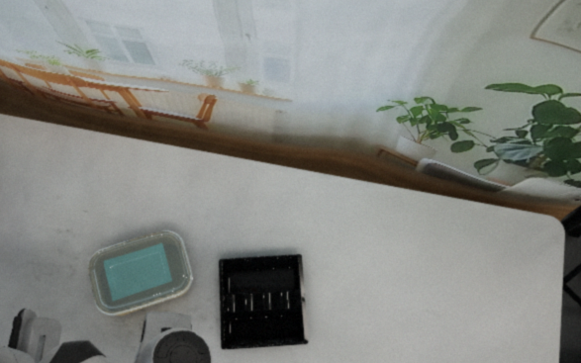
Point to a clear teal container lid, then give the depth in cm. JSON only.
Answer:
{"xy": [159, 255], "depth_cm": 116.6}

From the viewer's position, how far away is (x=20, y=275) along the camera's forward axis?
1.21 metres

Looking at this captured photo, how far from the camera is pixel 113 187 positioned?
1278 mm

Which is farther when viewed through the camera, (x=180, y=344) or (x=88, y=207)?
(x=88, y=207)

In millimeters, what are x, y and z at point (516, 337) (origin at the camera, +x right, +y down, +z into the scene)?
(390, 270, 1177)

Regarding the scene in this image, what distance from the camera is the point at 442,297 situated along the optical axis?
1203 mm

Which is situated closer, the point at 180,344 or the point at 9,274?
the point at 180,344

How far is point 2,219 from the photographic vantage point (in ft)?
4.11

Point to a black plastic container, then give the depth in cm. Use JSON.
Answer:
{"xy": [256, 296], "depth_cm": 117.4}

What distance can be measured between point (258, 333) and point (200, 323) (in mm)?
104

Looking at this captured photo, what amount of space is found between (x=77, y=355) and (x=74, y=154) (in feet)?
2.00

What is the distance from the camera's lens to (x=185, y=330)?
80.2 cm

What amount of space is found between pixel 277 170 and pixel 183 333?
547mm

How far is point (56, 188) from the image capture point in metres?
1.28

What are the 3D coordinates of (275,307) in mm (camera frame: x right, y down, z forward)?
(-26, 216, 1167)

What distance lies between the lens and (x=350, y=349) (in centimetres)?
116.7

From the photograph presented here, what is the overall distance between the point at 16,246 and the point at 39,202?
9.2 centimetres

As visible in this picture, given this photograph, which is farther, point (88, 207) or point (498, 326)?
point (88, 207)

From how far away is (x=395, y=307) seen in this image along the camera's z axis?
47.07 inches
